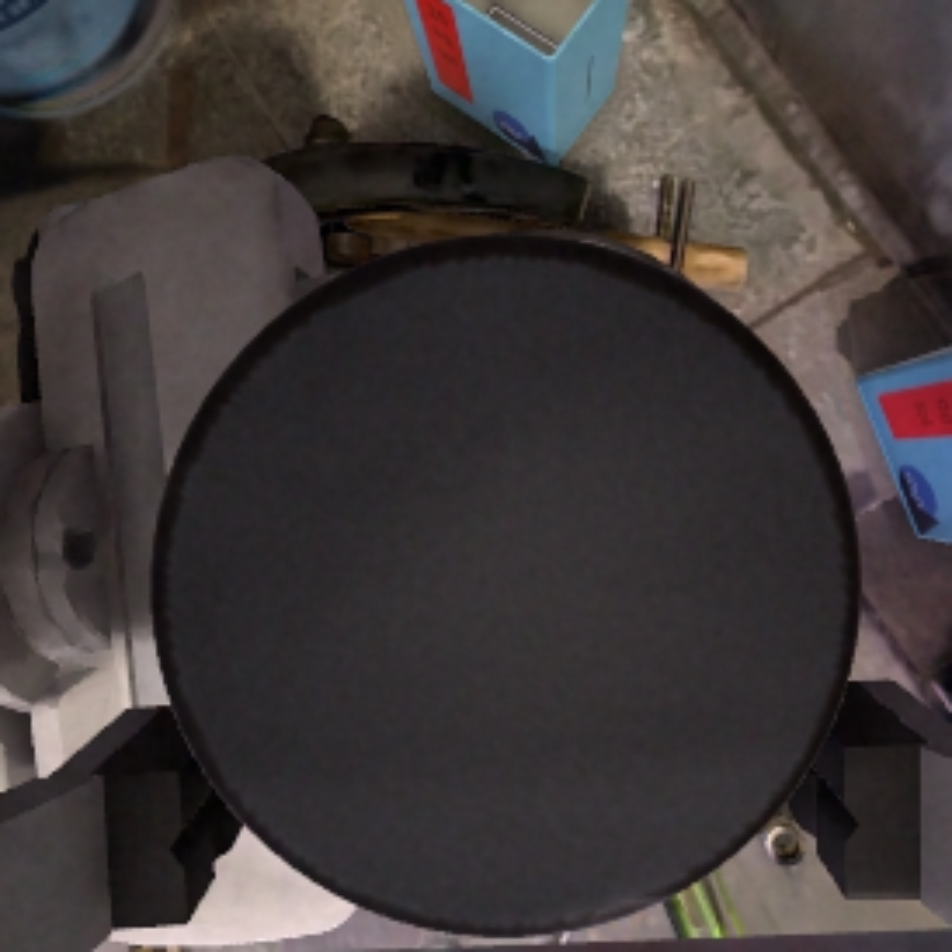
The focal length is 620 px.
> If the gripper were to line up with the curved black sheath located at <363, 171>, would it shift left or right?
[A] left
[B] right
A
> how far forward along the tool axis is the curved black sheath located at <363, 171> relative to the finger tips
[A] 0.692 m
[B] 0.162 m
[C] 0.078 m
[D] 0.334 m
D
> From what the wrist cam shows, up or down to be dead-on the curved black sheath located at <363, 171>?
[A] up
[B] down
A
